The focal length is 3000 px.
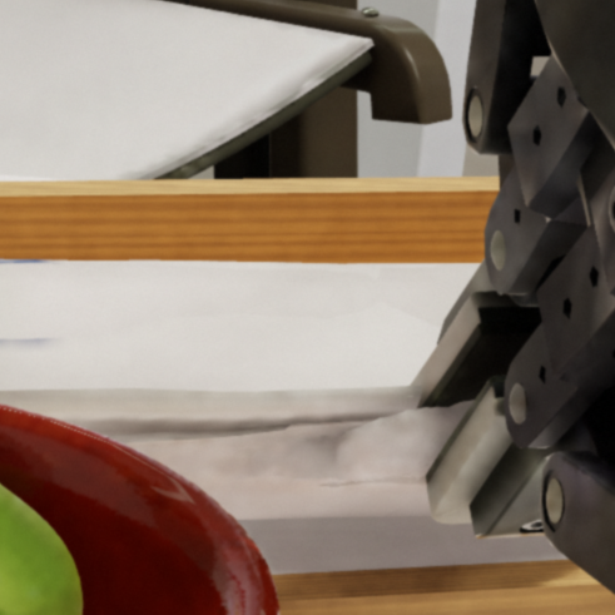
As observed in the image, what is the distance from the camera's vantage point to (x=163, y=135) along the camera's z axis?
1.195 m

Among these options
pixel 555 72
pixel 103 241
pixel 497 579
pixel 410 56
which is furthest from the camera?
pixel 410 56

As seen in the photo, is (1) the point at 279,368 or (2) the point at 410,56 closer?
(1) the point at 279,368

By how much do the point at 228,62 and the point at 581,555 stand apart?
88.8 centimetres

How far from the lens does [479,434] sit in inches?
15.87

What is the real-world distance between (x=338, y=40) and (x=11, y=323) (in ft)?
2.535

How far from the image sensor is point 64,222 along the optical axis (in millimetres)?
571

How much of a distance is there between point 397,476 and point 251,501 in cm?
2.9

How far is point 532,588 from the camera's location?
1.436ft

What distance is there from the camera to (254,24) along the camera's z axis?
4.151 feet

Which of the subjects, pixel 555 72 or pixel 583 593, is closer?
pixel 555 72

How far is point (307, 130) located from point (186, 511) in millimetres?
985

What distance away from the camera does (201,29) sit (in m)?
1.277

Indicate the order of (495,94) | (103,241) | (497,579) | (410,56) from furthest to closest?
1. (410,56)
2. (103,241)
3. (497,579)
4. (495,94)

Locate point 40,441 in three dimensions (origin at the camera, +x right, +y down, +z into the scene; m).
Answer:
(-0.030, 0.015, 0.334)

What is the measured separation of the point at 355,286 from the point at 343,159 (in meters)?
0.833

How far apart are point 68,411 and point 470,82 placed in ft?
0.239

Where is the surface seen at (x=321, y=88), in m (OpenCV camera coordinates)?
(0.006, -0.088, 1.211)

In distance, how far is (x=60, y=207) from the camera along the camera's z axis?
0.569 m

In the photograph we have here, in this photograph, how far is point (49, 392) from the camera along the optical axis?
41.4 cm

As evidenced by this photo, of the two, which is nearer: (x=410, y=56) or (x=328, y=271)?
(x=328, y=271)

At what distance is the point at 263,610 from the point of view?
0.983 ft

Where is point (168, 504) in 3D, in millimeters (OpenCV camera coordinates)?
(-15, 21, 322)
